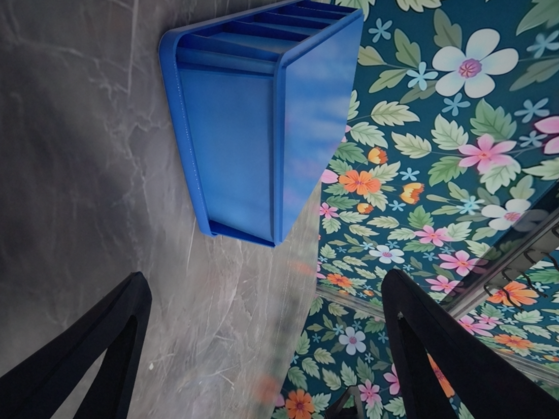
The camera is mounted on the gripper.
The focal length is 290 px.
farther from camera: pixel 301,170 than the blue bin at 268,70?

yes

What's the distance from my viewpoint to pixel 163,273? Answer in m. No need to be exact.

Approximately 0.18 m.

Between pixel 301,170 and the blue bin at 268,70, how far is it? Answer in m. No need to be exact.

The distance is about 0.08 m.

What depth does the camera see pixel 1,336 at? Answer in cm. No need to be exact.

Around 10 cm.

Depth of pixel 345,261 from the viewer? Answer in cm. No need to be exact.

Its depth is about 89 cm.

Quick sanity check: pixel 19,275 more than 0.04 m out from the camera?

yes

